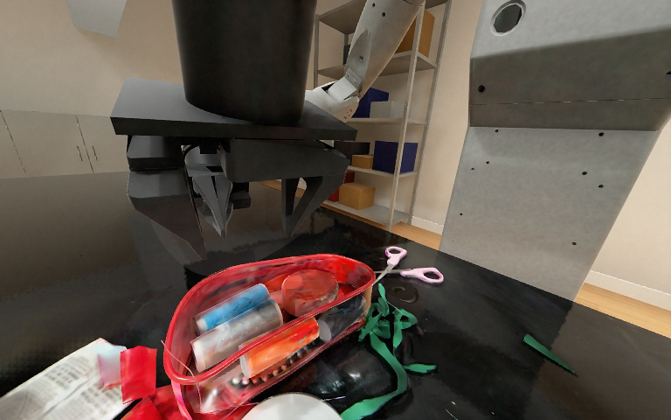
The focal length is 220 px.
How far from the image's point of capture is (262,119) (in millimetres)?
99

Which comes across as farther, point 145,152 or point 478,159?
point 478,159

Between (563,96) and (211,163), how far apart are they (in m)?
0.440

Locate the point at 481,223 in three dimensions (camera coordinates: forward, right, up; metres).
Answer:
(0.356, 0.236, -0.022)

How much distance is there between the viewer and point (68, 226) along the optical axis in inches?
13.32

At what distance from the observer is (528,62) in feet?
0.810

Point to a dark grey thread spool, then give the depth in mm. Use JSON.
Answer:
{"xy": [332, 323], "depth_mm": 162}

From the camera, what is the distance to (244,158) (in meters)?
0.101

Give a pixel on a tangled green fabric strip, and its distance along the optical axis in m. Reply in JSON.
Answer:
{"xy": [375, 327], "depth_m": 0.186}

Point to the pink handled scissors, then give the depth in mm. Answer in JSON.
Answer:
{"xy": [392, 259], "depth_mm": 287}

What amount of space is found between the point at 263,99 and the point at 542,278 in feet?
1.385

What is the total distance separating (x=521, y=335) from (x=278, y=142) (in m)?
0.252

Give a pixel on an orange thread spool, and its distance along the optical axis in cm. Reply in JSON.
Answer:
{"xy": [279, 349], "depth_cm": 13.8}

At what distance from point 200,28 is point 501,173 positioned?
38.3 centimetres

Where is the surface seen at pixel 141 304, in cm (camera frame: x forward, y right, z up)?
(20.1, -17.6, -8.6)

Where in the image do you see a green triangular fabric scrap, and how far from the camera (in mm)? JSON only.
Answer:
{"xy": [545, 352], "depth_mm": 176}

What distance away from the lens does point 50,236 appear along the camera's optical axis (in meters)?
0.306

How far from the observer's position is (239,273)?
202mm

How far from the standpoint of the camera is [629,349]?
18.5 cm

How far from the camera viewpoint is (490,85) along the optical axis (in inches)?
11.18

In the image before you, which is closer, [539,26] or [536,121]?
[539,26]

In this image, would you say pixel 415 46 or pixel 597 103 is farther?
pixel 415 46
